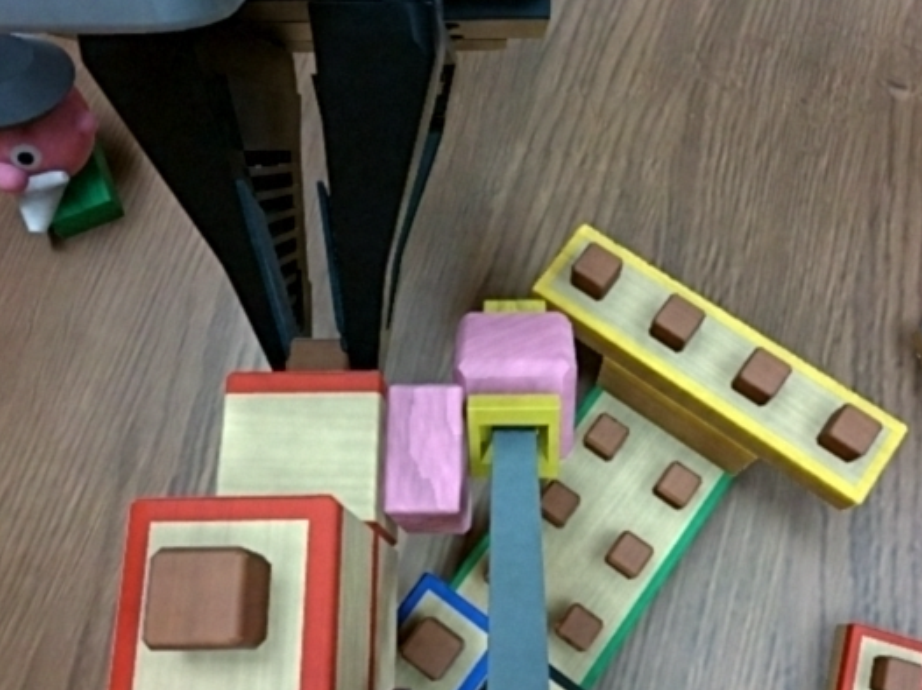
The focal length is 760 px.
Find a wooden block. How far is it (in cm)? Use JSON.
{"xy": [623, 393], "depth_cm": 28.9}
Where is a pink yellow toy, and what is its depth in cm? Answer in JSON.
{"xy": [421, 466], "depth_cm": 15.0}
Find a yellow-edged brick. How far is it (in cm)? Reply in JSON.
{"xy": [584, 282], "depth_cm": 25.3}
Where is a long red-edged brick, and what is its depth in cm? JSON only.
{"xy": [198, 676], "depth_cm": 10.7}
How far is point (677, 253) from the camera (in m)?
0.334
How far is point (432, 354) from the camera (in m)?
0.324
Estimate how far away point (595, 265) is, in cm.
25.0
